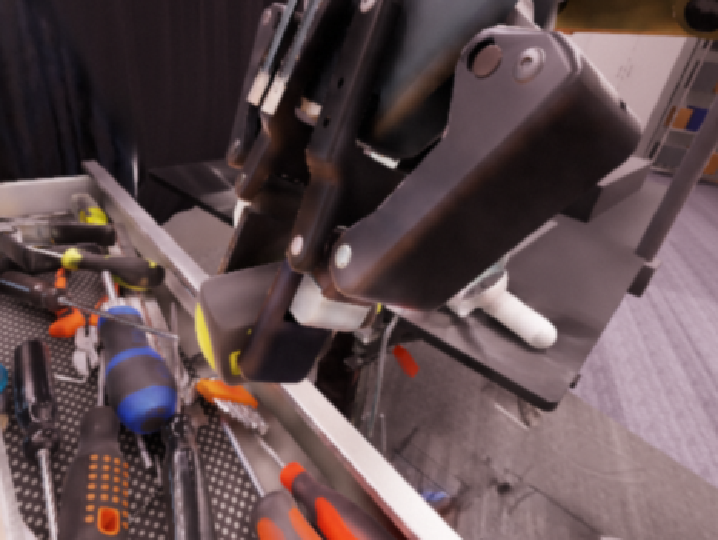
The photo places the point at (448, 436) at a depth of 130 cm.
In this photo, of the point at (26, 202) and the point at (26, 139), the one closer to the camera is the point at (26, 202).
Ranking the point at (549, 230) and the point at (431, 219) by depth, the farther comes out as the point at (549, 230).
